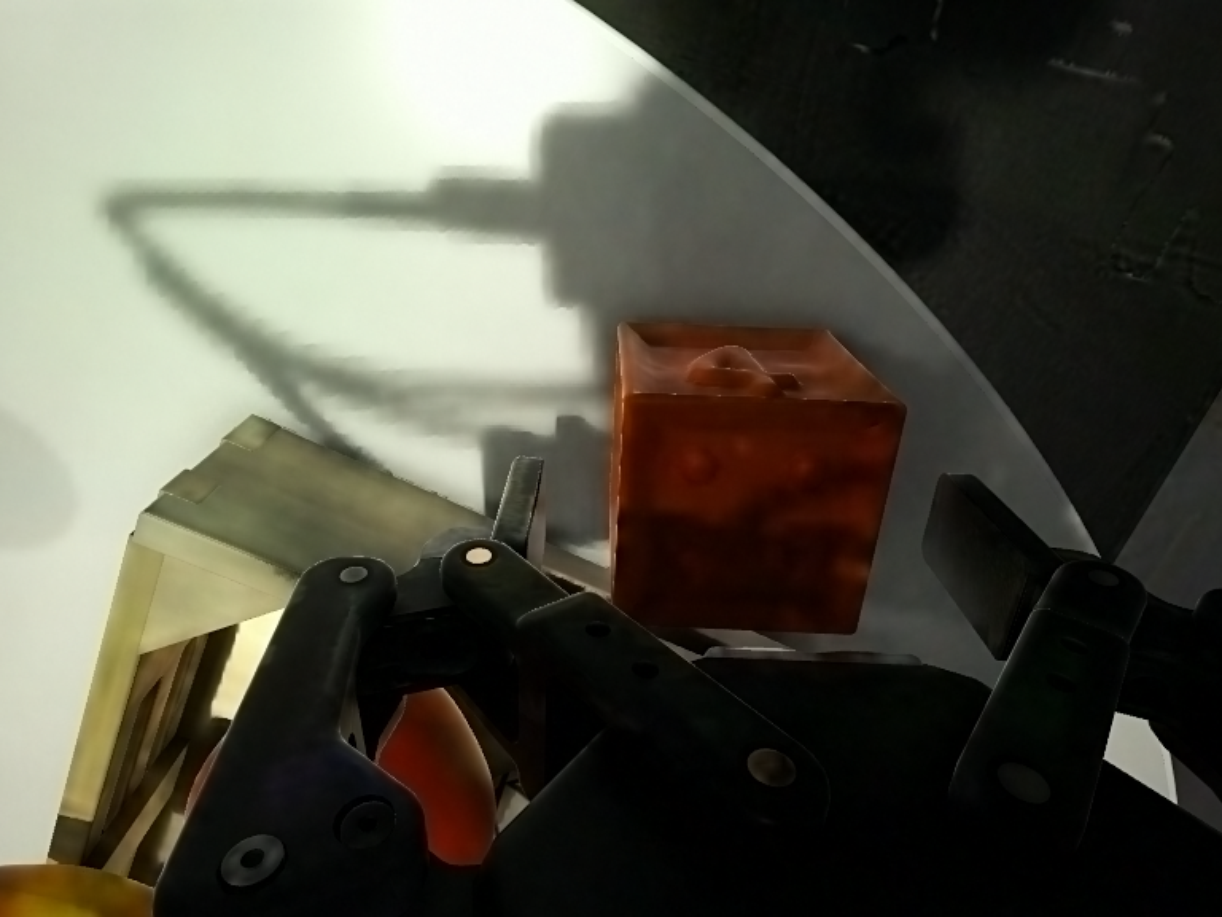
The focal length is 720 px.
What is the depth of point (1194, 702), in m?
0.110
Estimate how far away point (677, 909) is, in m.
0.066
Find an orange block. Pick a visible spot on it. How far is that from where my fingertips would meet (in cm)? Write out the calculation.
Where the fingertips would meet: pixel (728, 476), depth ≈ 17.1 cm
Orange block: pixel (723, 476), depth ≈ 14.4 cm
Forward = object depth - fingertip depth = 14.4 - 17.1 = -2.7 cm
Right of the fingertips ≈ -0.6 cm
Down from the fingertips ≈ -0.1 cm
Distance = √(forward² + right² + down²) = √((-2.7)² + (-0.6)² + (-0.1)²) = 2.8 cm
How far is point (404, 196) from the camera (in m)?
0.171
